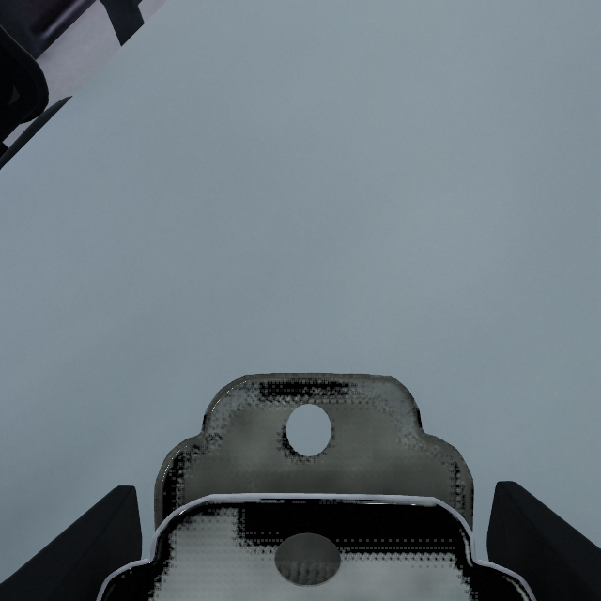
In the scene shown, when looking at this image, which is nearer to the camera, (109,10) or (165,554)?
(165,554)

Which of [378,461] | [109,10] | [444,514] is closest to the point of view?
[444,514]

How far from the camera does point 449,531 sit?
8.4cm

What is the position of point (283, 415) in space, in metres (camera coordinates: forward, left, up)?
(0.128, 0.003, -0.021)

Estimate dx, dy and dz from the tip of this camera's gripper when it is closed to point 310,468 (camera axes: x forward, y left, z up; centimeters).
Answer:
(1.0, 0.0, 0.5)

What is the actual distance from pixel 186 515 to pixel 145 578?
0.01 m

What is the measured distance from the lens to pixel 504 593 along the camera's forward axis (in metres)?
0.09

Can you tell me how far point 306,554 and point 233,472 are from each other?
20 millimetres

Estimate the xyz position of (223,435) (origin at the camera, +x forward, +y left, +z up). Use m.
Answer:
(0.128, 0.014, -0.024)

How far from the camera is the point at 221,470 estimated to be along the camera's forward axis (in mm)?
128

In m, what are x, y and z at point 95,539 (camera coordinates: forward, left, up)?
(0.095, 0.028, -0.032)

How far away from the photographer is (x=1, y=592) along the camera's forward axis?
81 millimetres

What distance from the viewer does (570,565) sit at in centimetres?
8.4

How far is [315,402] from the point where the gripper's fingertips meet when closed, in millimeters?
20

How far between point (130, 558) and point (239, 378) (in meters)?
0.04

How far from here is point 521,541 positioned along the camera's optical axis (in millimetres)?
100

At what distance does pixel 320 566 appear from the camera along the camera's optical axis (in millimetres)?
128

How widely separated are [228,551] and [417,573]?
0.02 meters

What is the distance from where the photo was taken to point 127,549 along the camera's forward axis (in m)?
0.11

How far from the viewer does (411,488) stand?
0.13m

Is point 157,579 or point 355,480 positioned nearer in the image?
point 157,579

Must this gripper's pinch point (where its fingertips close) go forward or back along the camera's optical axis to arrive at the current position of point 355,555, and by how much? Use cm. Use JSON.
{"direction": "back", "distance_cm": 3.2}

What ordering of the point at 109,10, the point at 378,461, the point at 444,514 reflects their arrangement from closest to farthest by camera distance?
the point at 444,514 < the point at 378,461 < the point at 109,10

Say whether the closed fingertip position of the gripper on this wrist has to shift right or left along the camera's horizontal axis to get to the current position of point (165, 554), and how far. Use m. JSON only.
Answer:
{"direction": "left", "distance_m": 0.019}

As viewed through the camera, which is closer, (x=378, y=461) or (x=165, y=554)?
(x=165, y=554)

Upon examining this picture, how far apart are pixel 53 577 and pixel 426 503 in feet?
0.15

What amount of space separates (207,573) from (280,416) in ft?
0.14
